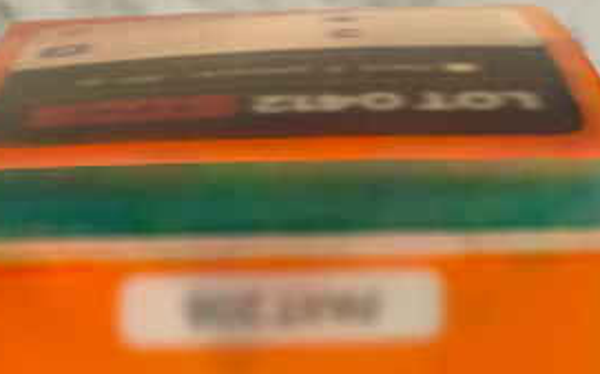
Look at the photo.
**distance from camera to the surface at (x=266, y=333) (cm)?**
11.1 cm

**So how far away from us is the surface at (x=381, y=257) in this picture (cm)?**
11.0 cm

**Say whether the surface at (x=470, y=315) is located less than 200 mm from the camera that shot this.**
Yes

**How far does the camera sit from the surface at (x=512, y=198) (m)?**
0.110 m

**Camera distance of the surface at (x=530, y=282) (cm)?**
11.1 cm

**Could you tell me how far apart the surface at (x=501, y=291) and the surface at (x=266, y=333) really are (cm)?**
1.6 cm

